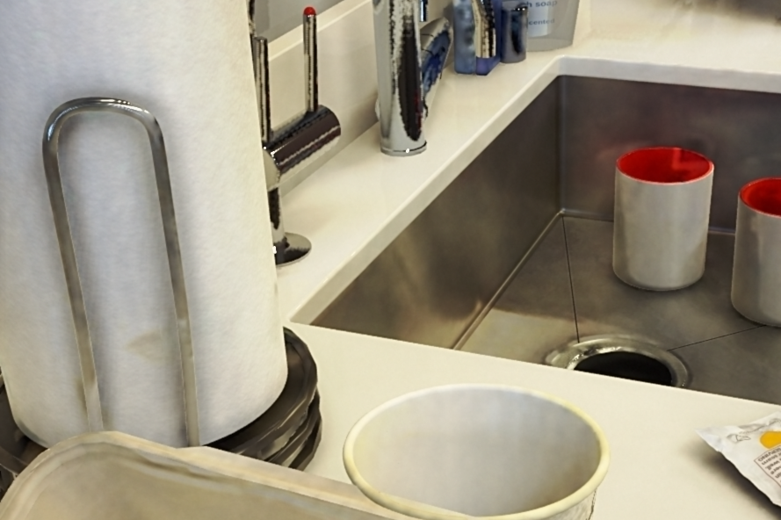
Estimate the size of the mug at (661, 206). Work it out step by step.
True span ≈ 13.5 cm
Endpoints: (657, 290), (665, 147)
Span in pixels = √((665 − 657)² + (290 − 147)²) = 143 px
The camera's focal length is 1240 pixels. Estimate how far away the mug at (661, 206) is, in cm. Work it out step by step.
Distance from the camera = focal length × true span / span in pixels = 1240 × 13.5 / 143 = 117.1 cm
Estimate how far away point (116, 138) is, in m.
0.491
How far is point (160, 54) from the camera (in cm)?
48.6
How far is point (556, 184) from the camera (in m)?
1.260
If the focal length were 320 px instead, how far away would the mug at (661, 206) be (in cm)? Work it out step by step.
Distance from the camera = focal length × true span / span in pixels = 320 × 13.5 / 143 = 30.2 cm
